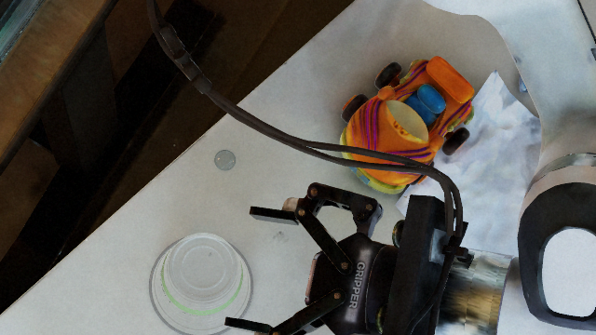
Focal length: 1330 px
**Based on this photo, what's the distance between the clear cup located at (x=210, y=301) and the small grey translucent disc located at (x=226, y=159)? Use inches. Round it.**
7 inches or so.

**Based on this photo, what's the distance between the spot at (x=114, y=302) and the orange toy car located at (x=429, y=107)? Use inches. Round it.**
13 inches or so.

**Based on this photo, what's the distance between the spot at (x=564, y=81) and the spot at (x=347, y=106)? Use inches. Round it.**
9 inches or so.

